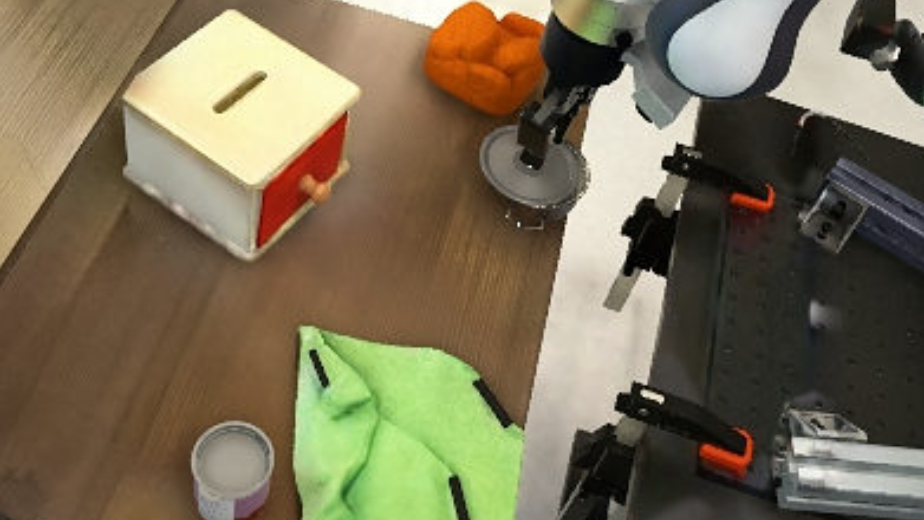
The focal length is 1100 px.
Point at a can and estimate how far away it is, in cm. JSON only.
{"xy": [225, 485], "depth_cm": 77.8}
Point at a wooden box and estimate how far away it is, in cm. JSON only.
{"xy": [225, 166], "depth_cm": 88.5}
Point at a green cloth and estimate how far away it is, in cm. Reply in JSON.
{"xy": [407, 485], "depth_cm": 83.9}
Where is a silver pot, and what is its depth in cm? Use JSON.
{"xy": [568, 206], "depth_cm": 103.8}
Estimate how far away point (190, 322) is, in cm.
91.2
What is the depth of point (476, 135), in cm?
110.6
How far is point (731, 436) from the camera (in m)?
0.815
